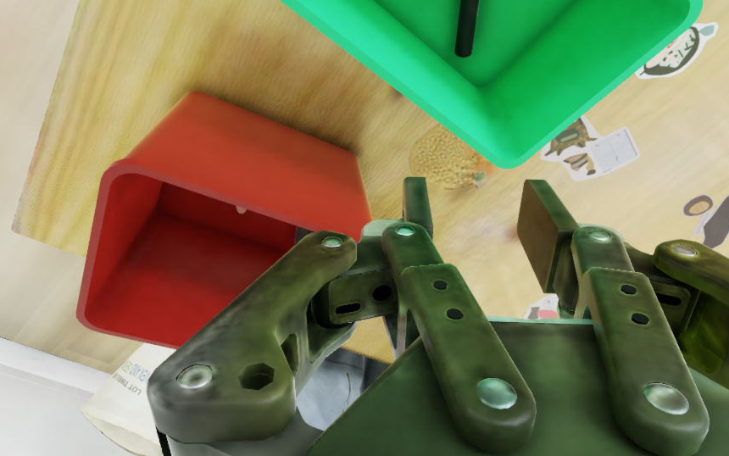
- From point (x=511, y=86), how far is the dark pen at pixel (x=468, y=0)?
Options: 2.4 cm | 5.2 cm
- 5.2 cm
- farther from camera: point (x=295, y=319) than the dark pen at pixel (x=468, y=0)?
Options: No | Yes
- No
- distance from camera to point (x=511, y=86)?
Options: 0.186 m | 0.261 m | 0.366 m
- 0.261 m
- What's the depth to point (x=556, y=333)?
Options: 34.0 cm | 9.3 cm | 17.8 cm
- 9.3 cm
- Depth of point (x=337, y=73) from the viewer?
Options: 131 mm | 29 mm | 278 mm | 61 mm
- 278 mm
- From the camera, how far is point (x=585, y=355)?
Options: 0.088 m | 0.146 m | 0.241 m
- 0.088 m
